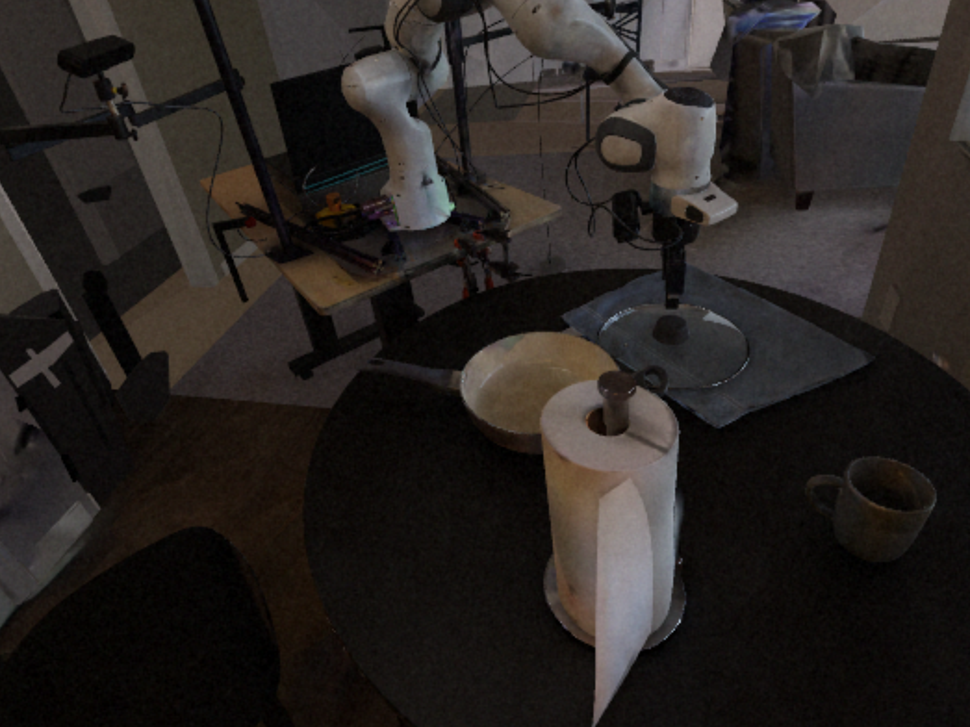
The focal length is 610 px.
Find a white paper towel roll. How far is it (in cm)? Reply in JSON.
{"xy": [594, 490], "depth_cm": 55.1}
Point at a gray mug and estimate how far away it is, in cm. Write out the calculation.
Position in the image: (891, 503)
Opposite edges: (836, 536), (907, 465)
Apparent size = sqrt((907 - 836)^2 + (536 - 465)^2) = 100 px
True size: about 11.9 cm
Distance from the camera = focal length * true size / apparent size = 610 * 11.9 / 100 = 72.6 cm
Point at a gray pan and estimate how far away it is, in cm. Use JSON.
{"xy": [494, 397], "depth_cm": 107.5}
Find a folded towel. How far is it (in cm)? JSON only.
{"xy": [802, 364], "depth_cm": 103.4}
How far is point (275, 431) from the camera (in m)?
2.22
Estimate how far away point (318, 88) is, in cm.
155.2
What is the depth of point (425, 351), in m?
1.23
